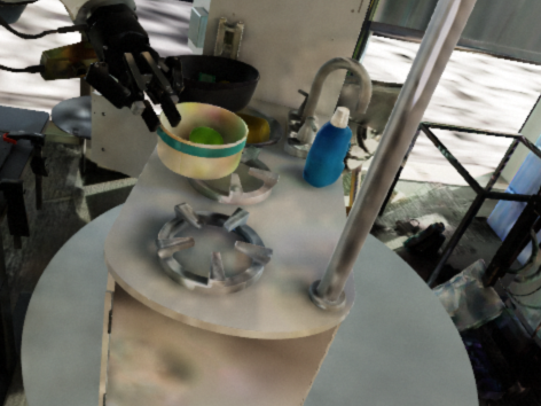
Is it the blue bottle at [319, 176] or the black bowl at [229, 73] that's closer to the camera?
Options: the black bowl | the blue bottle
Answer: the blue bottle
Could you estimate how far point [195, 285] is from the camera?
Options: 177 mm | 303 mm | 518 mm
Answer: 518 mm
What's the distance to point [307, 104] from the camera position?
Options: 397 mm | 832 mm
Answer: 832 mm
Depth reading at point [365, 186]?
Options: 4230 mm | 465 mm | 971 mm | 2027 mm
Answer: 465 mm
From the camera's point of view, which is nearer: point [332, 220] or point [424, 40]?
Options: point [332, 220] | point [424, 40]
Answer: point [424, 40]
Determine the distance from the blue bottle at [319, 176] to the black bowl at [229, 73].
Options: 313 mm | 149 mm
Answer: 313 mm
Tell me which of point [447, 309] and point [322, 44] is more distant from the lens.
Options: point [447, 309] | point [322, 44]
Answer: point [447, 309]
